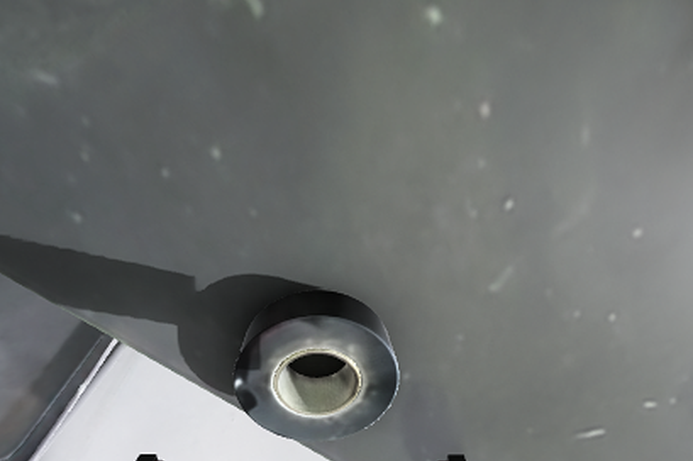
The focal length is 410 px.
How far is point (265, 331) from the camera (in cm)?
14.7
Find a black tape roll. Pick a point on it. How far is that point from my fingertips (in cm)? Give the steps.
Where the fingertips would meet: at (305, 459), depth ~ 12.6 cm
Black tape roll: at (329, 397), depth ~ 17.2 cm
Ahead = object depth - fingertip depth = 17.2 - 12.6 = 4.6 cm
Right of the fingertips ~ 0.5 cm
Down from the fingertips ~ -0.4 cm
Straight-line distance = sqrt(ahead**2 + right**2 + down**2) = sqrt(4.6**2 + 0.5**2 + (-0.4)**2) = 4.6 cm
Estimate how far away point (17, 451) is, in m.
0.410
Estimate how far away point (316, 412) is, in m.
0.166
